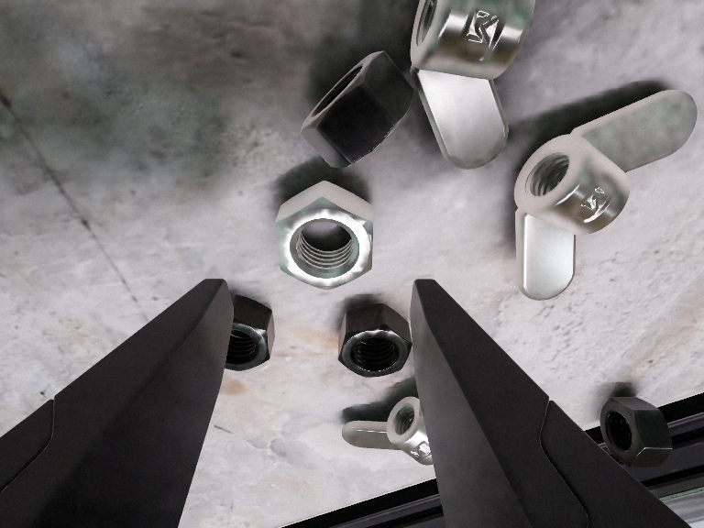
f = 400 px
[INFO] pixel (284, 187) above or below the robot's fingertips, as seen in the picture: Above.
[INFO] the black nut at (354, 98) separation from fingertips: 40 millimeters.
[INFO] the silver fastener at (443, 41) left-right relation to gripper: Right.
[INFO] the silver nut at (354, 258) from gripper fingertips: 19 millimeters.
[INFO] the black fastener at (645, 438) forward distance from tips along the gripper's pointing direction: 7 millimeters.
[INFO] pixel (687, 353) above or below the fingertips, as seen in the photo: Below.
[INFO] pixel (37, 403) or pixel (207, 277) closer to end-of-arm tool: Pixel (207, 277).
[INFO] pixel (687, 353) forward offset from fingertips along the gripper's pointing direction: 27 millimeters.
